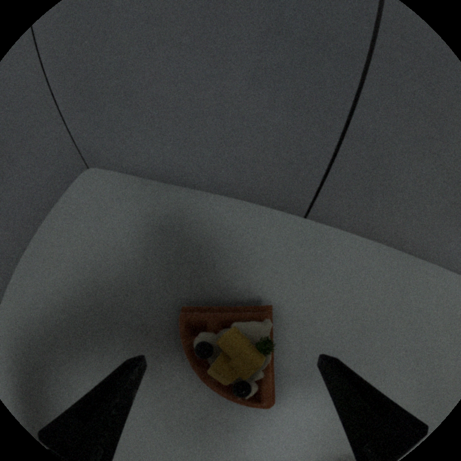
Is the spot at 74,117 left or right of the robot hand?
Left.
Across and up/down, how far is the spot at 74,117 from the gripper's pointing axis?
Left: 24.8 cm, then up: 23.6 cm.
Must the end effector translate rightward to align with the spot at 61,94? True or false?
False.
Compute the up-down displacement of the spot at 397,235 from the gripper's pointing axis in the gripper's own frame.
Up: 5.2 cm.
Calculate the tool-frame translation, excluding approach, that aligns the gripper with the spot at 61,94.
Left: 25.9 cm, then up: 26.8 cm.
